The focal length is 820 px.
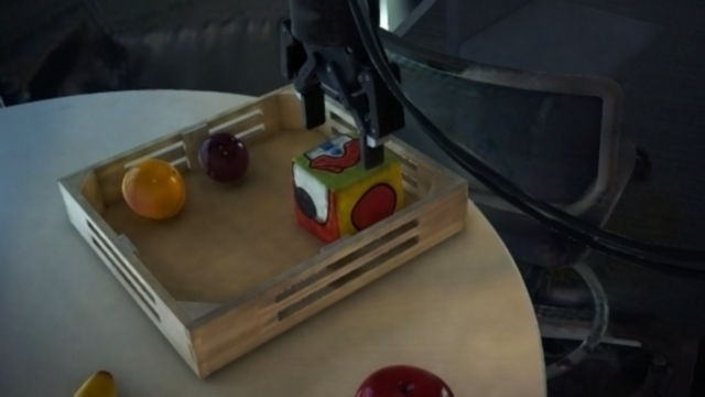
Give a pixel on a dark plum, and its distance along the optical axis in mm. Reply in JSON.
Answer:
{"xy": [217, 149], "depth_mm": 857}

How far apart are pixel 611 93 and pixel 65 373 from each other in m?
0.710

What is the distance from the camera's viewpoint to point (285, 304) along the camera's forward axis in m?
0.696

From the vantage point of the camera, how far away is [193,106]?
104.2 centimetres

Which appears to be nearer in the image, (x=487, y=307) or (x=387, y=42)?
(x=487, y=307)

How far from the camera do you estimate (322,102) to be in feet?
2.557

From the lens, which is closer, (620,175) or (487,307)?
(487,307)

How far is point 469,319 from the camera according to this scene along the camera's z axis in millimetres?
709

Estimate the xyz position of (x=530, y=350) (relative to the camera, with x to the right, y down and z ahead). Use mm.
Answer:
(146, 124, 676)

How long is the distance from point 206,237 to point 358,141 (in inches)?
7.02

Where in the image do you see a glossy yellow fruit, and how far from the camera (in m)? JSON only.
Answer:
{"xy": [158, 190], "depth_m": 0.808}

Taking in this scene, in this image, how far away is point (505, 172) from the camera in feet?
3.896

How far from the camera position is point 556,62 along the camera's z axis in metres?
2.347

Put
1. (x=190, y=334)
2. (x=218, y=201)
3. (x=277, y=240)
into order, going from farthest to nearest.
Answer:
1. (x=218, y=201)
2. (x=277, y=240)
3. (x=190, y=334)

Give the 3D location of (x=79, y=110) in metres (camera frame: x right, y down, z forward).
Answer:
(-0.349, -0.112, 1.052)

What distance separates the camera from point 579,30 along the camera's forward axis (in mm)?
2503

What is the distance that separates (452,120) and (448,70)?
99 mm

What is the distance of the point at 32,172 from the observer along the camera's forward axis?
941 millimetres

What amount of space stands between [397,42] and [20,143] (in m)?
0.512
